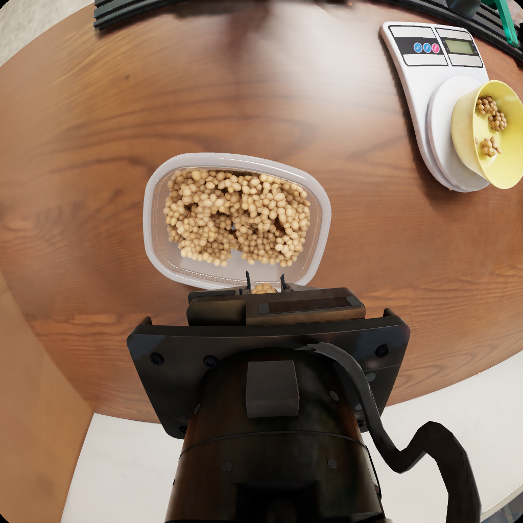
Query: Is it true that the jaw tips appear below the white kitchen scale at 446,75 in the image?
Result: yes
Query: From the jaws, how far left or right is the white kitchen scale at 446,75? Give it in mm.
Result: right 210
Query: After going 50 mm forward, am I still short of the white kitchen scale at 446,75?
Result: yes
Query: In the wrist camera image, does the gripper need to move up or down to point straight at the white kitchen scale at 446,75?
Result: up
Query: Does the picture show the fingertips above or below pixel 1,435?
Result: above
